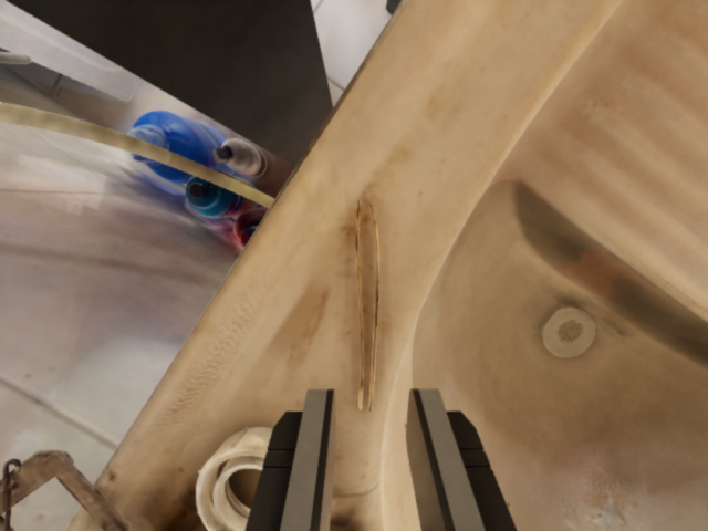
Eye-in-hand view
* **Cam-frame gripper up/down to face the rusty metal bracket at pixel (x=30, y=476):** down
* **hand lateral shift for the yellow hose at pixel (x=17, y=116) (inches; positive means right):** -12
* **the spot at pixel (x=696, y=63) from fingertips, gripper axes (inches; positive means right and up and forward):** +7, +4, +6
* **side offset from the gripper to the rusty metal bracket at pixel (x=30, y=476) (inches; count right as positive):** -5
* **fingertip move to the spot at pixel (x=466, y=128) (inches; count right and up and forward as positive):** +1, +3, +3
* **jaws-to-spot at pixel (x=674, y=38) translation (inches; positive means right and up and forward):** +7, +4, +6
* **end effector advance needed to reach the yellow hose at pixel (x=17, y=116) (inches):** 11
